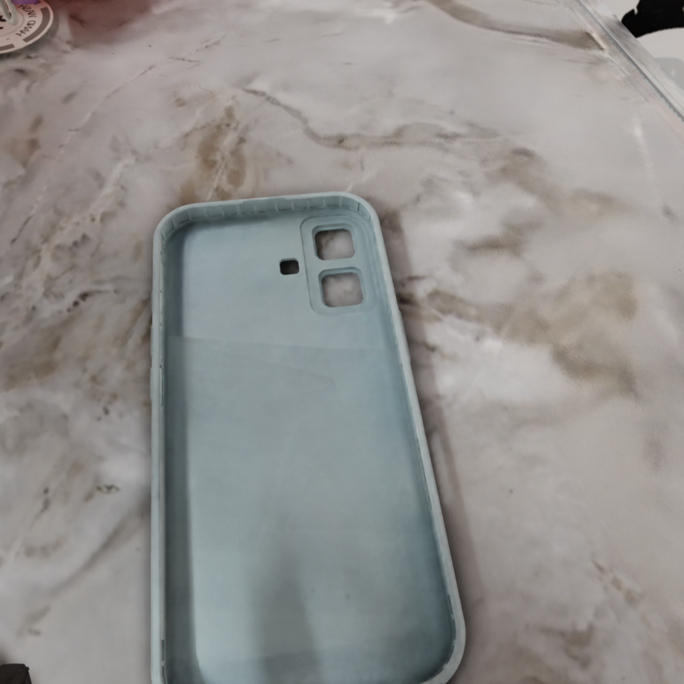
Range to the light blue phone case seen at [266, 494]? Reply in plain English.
It's roughly 15.7 cm from the lens.
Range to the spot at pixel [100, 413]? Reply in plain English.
It's roughly 17.0 cm from the lens.
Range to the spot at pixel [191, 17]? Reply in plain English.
It's roughly 25.8 cm from the lens.
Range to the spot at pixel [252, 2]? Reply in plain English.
It's roughly 26.5 cm from the lens.
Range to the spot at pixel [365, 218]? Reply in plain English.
It's roughly 19.9 cm from the lens.
